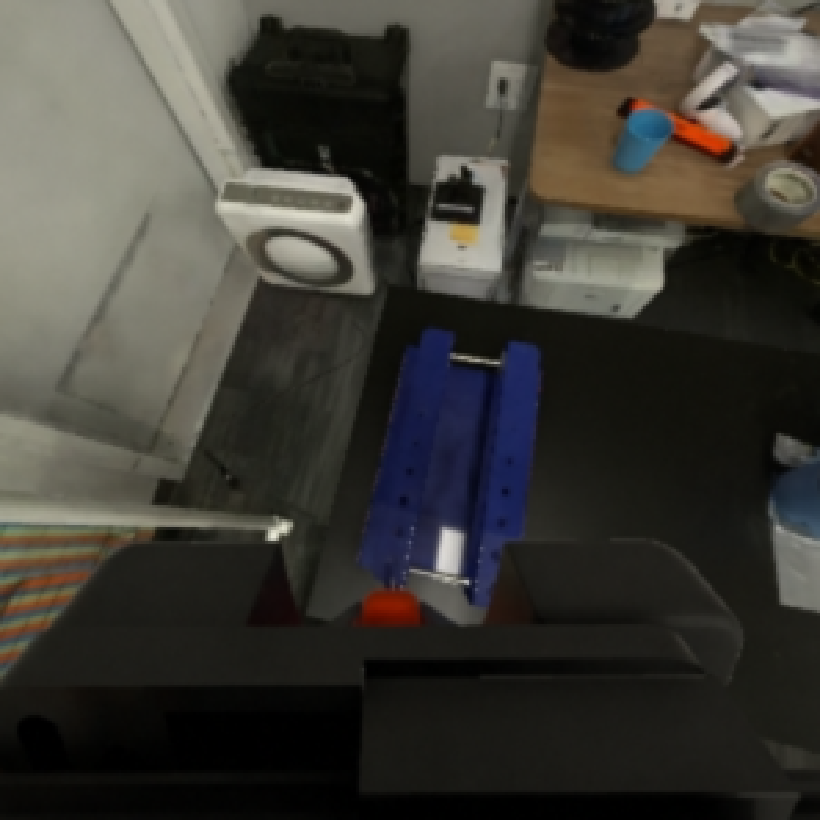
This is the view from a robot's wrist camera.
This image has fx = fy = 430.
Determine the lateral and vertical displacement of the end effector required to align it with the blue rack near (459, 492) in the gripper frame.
Right by 64mm, down by 111mm.

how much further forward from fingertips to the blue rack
210mm.

